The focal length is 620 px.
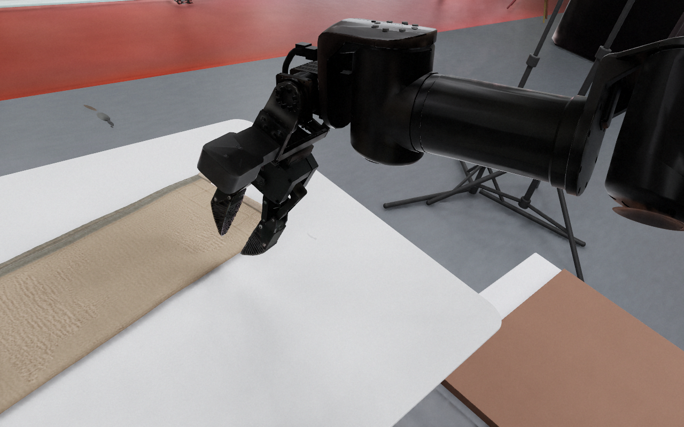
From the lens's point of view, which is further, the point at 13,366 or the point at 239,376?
the point at 239,376

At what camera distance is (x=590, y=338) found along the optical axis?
1413 mm

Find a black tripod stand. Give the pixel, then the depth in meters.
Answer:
(533, 186), 2.513 meters

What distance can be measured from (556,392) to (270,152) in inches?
35.80

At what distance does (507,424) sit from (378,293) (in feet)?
1.554

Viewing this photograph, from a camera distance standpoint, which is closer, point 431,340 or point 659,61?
point 659,61

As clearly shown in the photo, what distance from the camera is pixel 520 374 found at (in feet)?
4.152

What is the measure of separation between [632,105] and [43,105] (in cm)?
243.1

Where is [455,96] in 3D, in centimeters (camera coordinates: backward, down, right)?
(-54.3, -10.2, 9.9)

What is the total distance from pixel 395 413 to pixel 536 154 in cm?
36.2

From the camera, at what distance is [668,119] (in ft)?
1.393

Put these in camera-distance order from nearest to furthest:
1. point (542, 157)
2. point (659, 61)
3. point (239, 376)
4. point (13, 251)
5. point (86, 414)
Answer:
point (659, 61) → point (542, 157) → point (86, 414) → point (239, 376) → point (13, 251)

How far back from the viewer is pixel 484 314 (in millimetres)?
900

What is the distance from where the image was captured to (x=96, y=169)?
0.918m

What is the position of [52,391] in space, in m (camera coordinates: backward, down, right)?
(-0.623, 0.179, -0.291)

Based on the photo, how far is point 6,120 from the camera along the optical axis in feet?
7.501

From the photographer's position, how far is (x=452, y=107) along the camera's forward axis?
54.0 centimetres

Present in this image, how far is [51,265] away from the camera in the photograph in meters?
0.746
